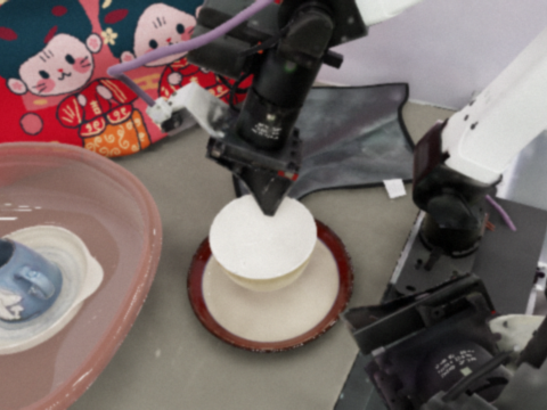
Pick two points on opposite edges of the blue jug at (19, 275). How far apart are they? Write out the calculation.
Actual size ~ 10.8 cm
Opposite edges: (12, 239), (29, 321)
Apparent size = sqrt((29 - 12)**2 + (321 - 239)**2) = 84 px
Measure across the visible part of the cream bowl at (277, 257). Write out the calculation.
Actual size ~ 11.6 cm
Opposite edges: (209, 239), (314, 246)
Apparent size = sqrt((314 - 209)**2 + (246 - 239)**2) = 105 px
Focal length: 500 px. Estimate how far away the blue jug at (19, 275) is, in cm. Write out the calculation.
Depth = focal length * actual size / apparent size = 500 * 10.8 / 84 = 64.3 cm
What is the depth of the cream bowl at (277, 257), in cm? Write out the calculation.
Depth = focal length * actual size / apparent size = 500 * 11.6 / 105 = 55.2 cm
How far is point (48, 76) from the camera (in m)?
0.749
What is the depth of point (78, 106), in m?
0.788
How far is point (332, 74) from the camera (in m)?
0.927
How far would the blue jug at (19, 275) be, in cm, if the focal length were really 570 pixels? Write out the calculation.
Depth = focal length * actual size / apparent size = 570 * 10.8 / 84 = 73.3 cm
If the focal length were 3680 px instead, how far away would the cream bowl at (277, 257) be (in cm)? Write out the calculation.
Depth = focal length * actual size / apparent size = 3680 * 11.6 / 105 = 406.6 cm
